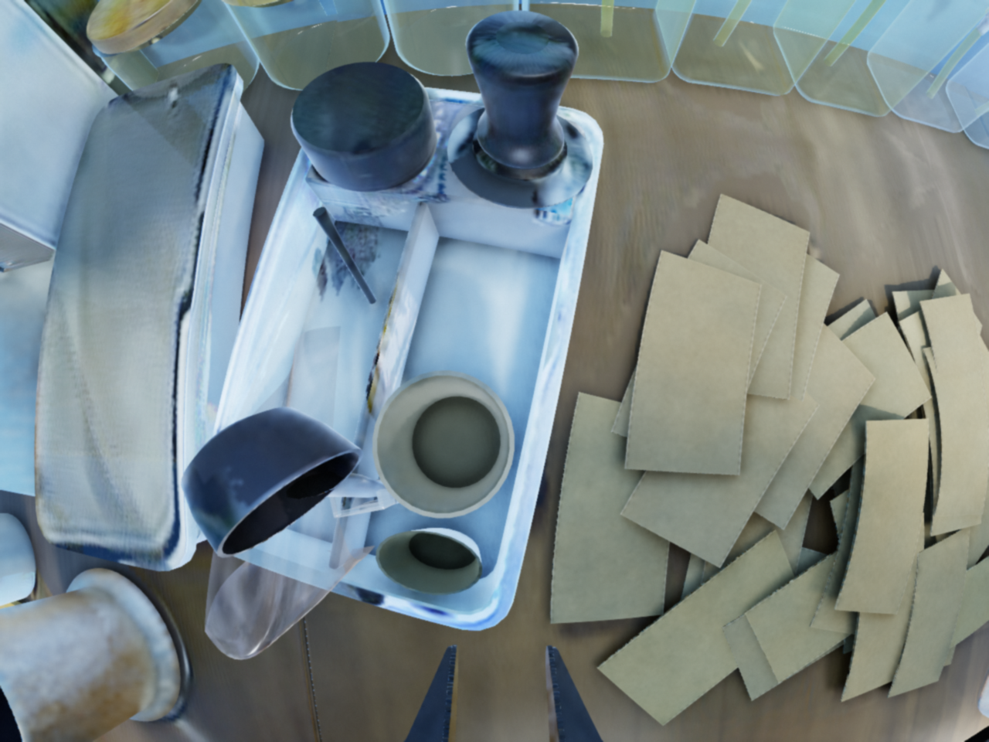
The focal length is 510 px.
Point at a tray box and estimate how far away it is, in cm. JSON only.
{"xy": [206, 389], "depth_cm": 22.6}
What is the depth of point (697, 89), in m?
0.29
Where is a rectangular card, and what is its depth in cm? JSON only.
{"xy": [970, 421], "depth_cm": 22.7}
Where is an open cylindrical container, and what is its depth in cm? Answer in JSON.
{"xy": [457, 423], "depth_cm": 24.4}
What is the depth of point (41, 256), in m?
0.22
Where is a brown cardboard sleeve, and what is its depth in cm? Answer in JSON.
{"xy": [719, 319], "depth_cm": 25.3}
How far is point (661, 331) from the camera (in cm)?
25.6
